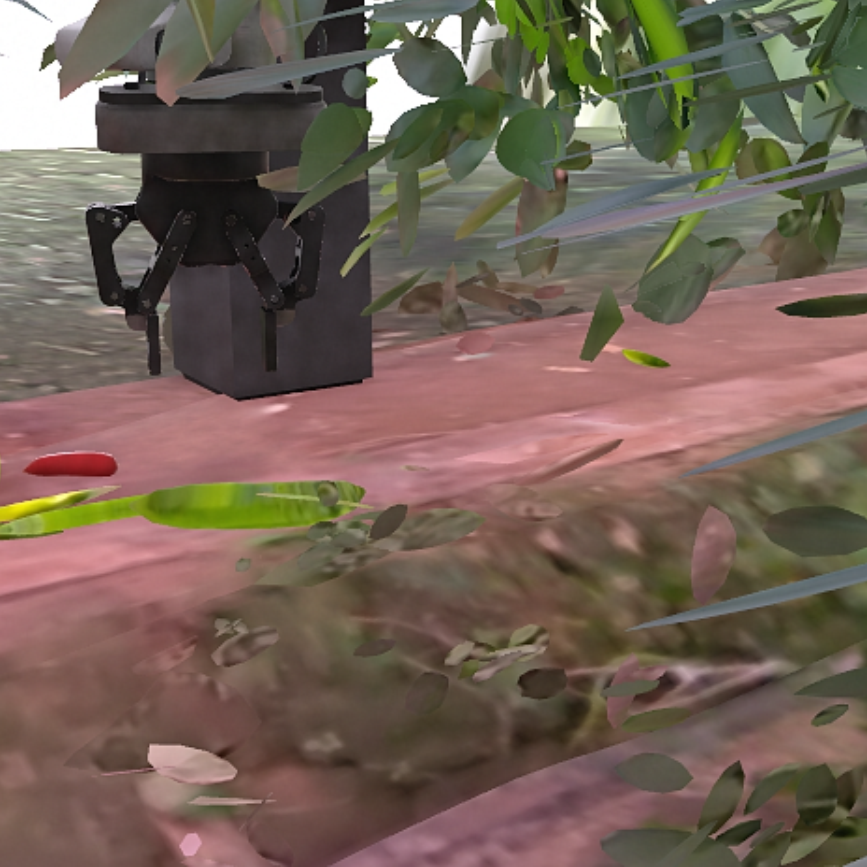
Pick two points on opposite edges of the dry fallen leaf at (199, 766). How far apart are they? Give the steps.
Real size ≈ 4.1 cm
Edge pixels: (147, 760), (237, 771)
Apparent size = sqrt((237 - 147)^2 + (771 - 760)^2) = 91 px
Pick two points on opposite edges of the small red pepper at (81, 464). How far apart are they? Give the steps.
Real size ≈ 6.0 cm
Edge pixels: (28, 464), (117, 464)
Apparent size = 117 - 28 = 89 px
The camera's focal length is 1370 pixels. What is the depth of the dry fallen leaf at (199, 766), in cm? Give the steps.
Distance = focal length * real size / apparent size = 1370 * 4.1 / 91 = 61.7 cm
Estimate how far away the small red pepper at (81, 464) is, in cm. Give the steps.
Distance = focal length * real size / apparent size = 1370 * 6.0 / 89 = 92.4 cm
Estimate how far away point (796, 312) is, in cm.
62.6
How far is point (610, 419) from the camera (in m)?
1.07
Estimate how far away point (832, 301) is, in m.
0.63
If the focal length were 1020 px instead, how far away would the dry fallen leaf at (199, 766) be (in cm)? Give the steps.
Distance = focal length * real size / apparent size = 1020 * 4.1 / 91 = 46.0 cm
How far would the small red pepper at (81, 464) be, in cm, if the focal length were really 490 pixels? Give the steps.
Distance = focal length * real size / apparent size = 490 * 6.0 / 89 = 33.0 cm
